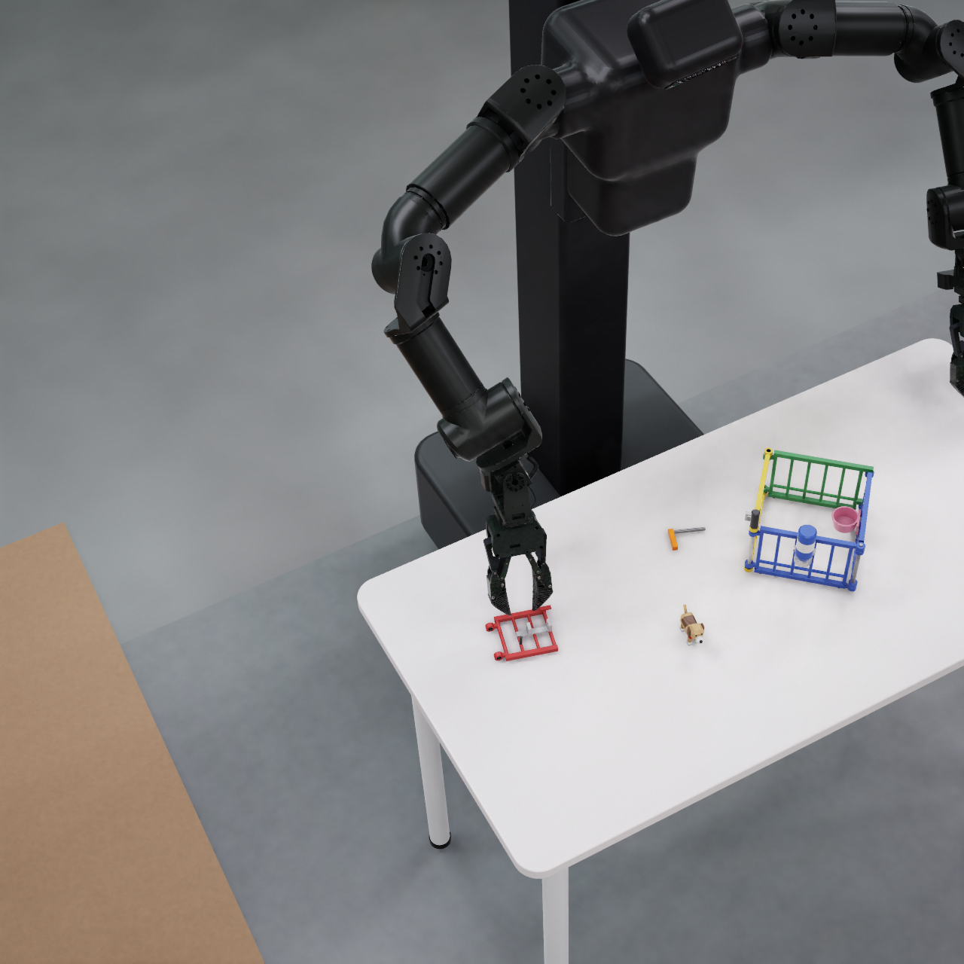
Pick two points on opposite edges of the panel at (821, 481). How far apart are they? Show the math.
Actual size ≈ 14.5 cm
Edge pixels: (771, 473), (860, 488)
Size in pixels = √((860 - 771)² + (488 - 473)²) = 90 px
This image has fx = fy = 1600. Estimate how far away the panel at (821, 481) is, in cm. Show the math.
Distance from the camera = focal length × actual size / size in pixels = 1600 × 14.5 / 90 = 257.8 cm
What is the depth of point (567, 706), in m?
2.432
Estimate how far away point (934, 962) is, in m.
2.969
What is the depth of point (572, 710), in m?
2.426
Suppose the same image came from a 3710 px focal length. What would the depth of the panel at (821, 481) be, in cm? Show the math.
Distance from the camera = focal length × actual size / size in pixels = 3710 × 14.5 / 90 = 597.7 cm
